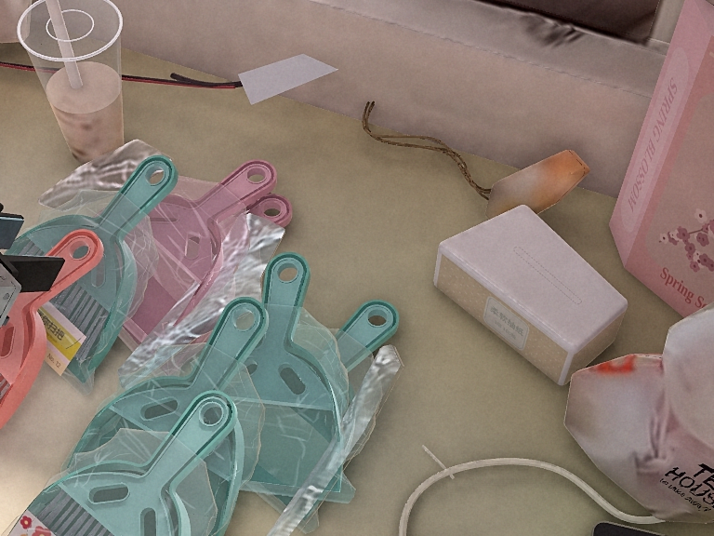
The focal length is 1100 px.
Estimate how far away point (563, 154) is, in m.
0.99
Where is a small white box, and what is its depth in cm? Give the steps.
Position in the image: (552, 311)
Opposite edges: (465, 230), (597, 355)
Size in the image = √((597 - 465)² + (355 - 230)²) = 182 px
True size ≈ 15.4 cm
Distance = focal length · true size / size in the image = 1100 · 15.4 / 182 = 93.1 cm
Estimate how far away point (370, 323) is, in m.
0.94
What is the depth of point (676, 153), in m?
0.88
